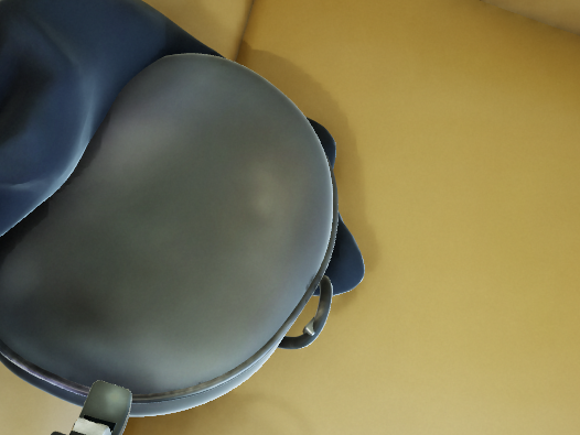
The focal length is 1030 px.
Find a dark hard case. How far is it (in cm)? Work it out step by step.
Location: (184, 287)
Endpoints: (61, 399), (303, 114)
Size in the image = sqrt((303 - 61)^2 + (399 - 114)^2) = 374 px
Physical size ≈ 22.9 cm
Depth = focal length * physical size / size in the image = 1030 * 22.9 / 374 = 63.1 cm
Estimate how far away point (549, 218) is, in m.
0.781
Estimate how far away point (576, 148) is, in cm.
80.6
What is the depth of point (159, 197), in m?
0.623
